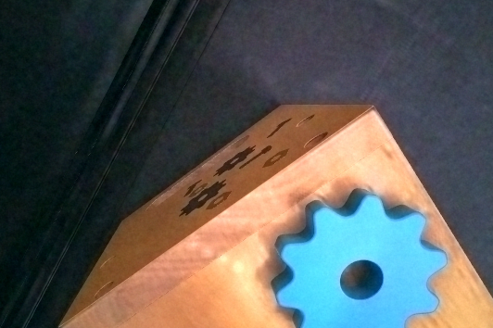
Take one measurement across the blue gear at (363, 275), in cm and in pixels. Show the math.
Actual size ≈ 5.5 cm
Edge pixels: (276, 241), (438, 305)
Size in the image = √((438 − 276)² + (305 − 241)²) = 174 px
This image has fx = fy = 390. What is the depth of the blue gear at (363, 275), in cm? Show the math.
Distance from the camera = focal length × actual size ÷ size in the image = 390 × 5.5 ÷ 174 = 12.3 cm
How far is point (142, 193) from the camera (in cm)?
25.5
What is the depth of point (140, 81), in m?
0.22
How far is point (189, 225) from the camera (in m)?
0.14
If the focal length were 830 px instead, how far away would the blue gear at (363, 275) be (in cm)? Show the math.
Distance from the camera = focal length × actual size ÷ size in the image = 830 × 5.5 ÷ 174 = 26.2 cm
